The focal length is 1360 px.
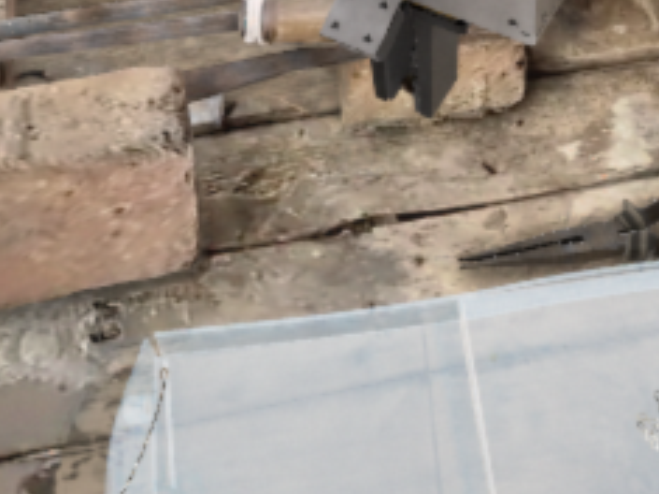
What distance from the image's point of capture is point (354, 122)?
793mm

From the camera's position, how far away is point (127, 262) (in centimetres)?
73.0

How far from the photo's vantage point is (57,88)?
2.274 feet

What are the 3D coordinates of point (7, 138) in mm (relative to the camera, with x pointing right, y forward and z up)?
(-157, 675, 54)

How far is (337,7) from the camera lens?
1.866ft

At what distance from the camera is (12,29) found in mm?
762

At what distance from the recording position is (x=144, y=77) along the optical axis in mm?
693

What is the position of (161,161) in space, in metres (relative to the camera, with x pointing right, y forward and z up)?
(-0.081, 0.665, 0.042)

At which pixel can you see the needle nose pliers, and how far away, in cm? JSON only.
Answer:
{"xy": [562, 245], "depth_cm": 72.1}

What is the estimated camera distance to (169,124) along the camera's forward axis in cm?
67.4

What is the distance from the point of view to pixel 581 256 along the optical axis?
720mm
